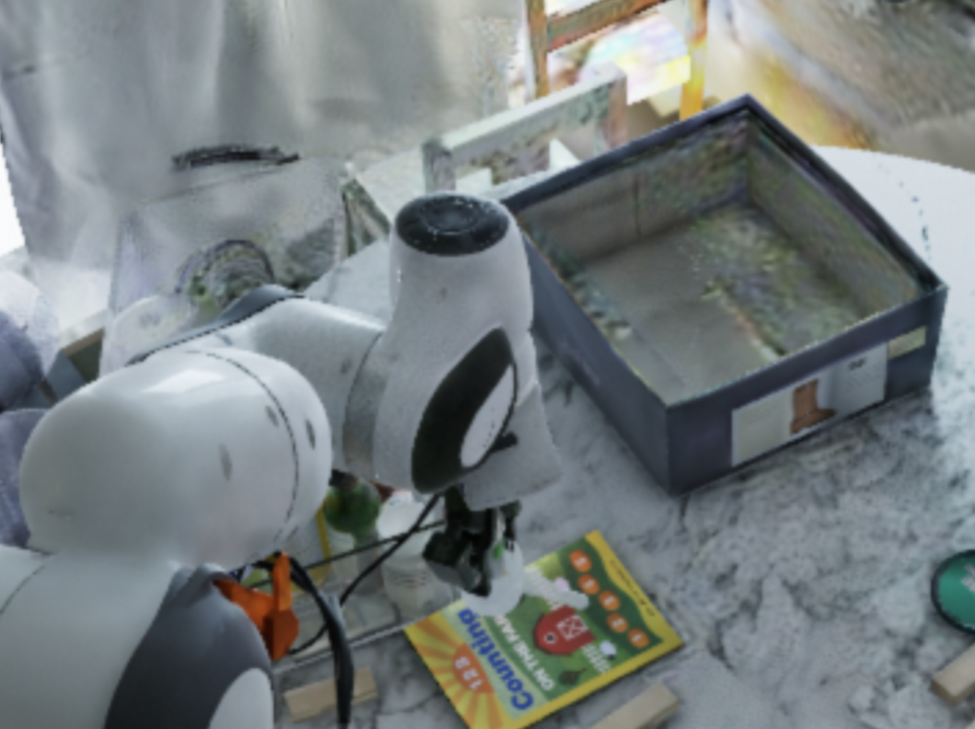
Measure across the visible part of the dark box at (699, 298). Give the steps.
Real size ~ 30.7 cm
Opposite edges: (559, 361), (883, 216)
Apparent size = sqrt((883 - 559)**2 + (361 - 216)**2) = 355 px
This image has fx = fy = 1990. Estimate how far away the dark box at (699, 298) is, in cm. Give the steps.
Distance = focal length * real size / apparent size = 1990 * 30.7 / 355 = 172.1 cm
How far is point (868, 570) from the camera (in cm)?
165.5
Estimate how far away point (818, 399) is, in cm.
170.9
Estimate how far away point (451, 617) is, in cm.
166.1
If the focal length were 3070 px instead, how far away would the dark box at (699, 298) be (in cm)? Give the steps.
Distance = focal length * real size / apparent size = 3070 * 30.7 / 355 = 265.5 cm
